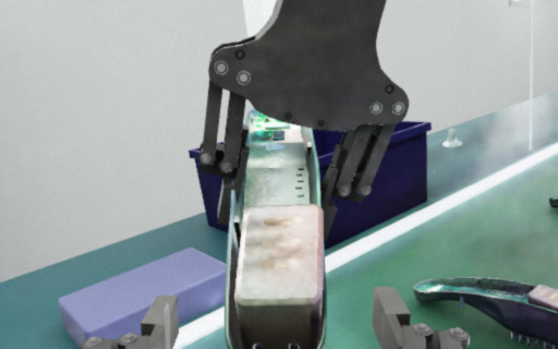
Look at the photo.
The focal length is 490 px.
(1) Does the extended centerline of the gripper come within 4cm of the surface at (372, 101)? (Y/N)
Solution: N
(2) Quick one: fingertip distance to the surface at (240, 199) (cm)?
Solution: 8.0
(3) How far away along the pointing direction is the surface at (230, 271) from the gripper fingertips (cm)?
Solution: 2.0
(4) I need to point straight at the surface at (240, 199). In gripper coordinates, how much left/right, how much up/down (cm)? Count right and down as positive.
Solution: -1.8, -2.0
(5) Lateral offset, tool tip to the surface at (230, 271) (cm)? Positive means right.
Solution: -1.8
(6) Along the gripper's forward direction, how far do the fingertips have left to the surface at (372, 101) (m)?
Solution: 0.059
